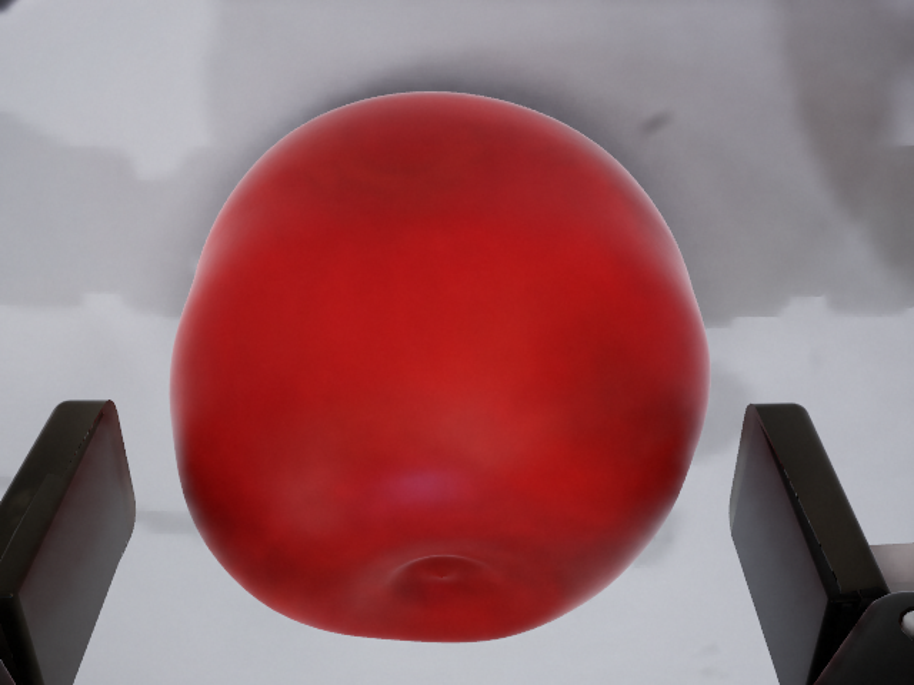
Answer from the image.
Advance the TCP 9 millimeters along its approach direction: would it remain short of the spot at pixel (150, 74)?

yes

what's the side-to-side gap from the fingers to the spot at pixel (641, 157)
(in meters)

0.032 meters right, approximately.

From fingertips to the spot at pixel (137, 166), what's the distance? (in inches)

approx 2.3 inches

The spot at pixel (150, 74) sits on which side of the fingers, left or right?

Left.

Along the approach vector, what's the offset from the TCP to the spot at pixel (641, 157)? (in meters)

Estimated 0.023 meters.

